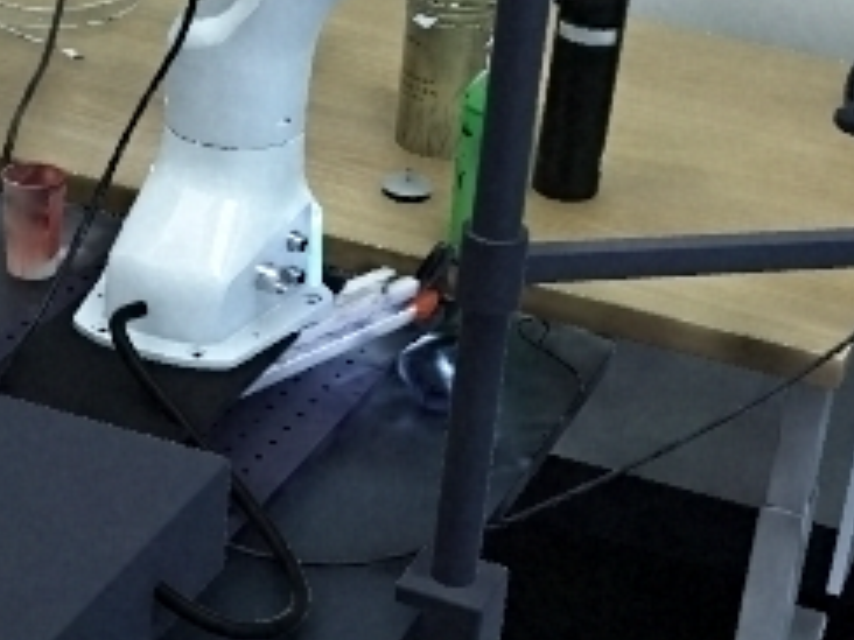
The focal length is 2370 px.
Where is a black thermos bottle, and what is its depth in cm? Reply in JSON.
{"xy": [558, 169], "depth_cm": 222.4}
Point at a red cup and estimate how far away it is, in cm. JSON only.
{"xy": [22, 225], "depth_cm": 199.0}
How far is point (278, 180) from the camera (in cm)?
182.7
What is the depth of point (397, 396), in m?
1.890
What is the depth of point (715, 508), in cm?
306.1
